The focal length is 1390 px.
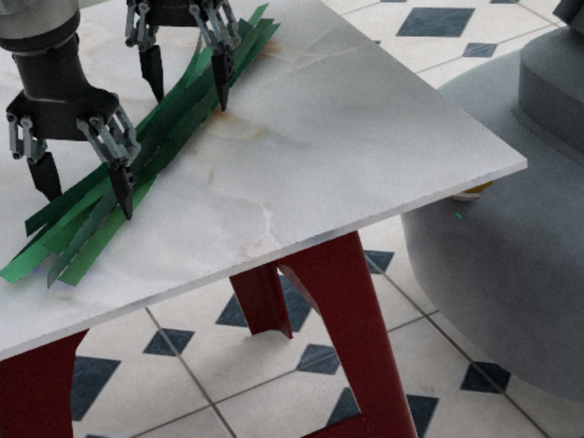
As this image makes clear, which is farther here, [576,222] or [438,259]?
[438,259]

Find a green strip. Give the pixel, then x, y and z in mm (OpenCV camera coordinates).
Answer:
[100,172], at (-168, -41, 1217)

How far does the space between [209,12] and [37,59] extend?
9.23 inches

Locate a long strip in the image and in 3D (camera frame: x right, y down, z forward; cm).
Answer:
[174, 112], at (-11.1, -10.1, 131.2)

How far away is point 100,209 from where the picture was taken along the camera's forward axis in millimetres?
1168

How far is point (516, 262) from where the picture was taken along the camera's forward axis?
1456mm

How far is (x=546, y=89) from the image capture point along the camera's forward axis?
1.551 m

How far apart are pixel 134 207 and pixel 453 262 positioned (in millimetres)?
486

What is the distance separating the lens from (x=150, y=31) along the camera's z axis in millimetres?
1325

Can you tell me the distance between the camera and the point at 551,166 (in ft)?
5.007

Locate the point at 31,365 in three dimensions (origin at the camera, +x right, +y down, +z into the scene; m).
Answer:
(-0.226, 0.127, 1.204)

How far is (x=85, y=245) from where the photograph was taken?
3.763ft

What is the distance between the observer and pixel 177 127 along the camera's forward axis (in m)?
1.308

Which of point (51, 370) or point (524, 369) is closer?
point (51, 370)

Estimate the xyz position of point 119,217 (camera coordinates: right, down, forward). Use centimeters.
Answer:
(-14.7, -0.2, 118.7)

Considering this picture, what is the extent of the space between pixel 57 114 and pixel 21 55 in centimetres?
6.6

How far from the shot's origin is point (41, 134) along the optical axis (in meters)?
1.141

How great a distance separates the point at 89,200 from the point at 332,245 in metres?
0.233

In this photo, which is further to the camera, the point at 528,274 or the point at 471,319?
the point at 471,319
